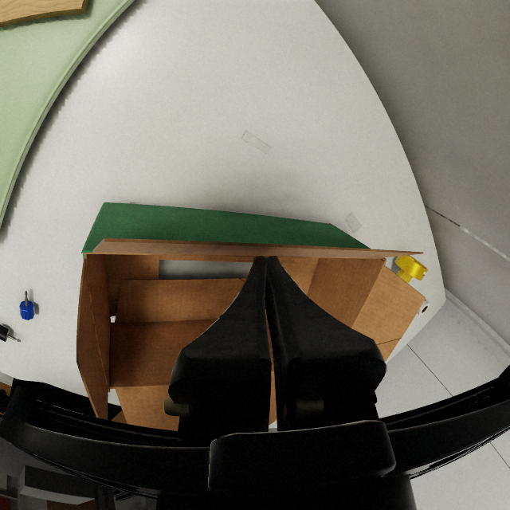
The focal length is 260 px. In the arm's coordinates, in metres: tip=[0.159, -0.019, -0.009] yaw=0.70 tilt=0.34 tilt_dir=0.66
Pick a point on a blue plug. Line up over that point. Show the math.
Blue plug: pixel (25, 307)
Where the gripper would land: (254, 251)
Error right in the picture ≈ -0.219 m
Error up in the picture ≈ -0.078 m
Picture right, in the arm's axes = (cos(yaw), sin(yaw)) = (cos(0.70), sin(0.70)) = (0.765, 0.644)
Picture up, in the arm's axes = (-sin(yaw), cos(yaw)) = (-0.644, 0.765)
Move = error right × picture right + error up × picture up = -0.219 × (0.765, 0.644) + (-0.078) × (-0.644, 0.765) = (-0.117, -0.201) m
Goal = tip + move = (0.159, -0.019) + (-0.117, -0.201) = (0.042, -0.220) m
Length of the move = √((-0.117)² + (-0.201)²) = 0.233 m
Lined up before moving (within 0.02 m)? 0.233 ≥ 0.02, so no
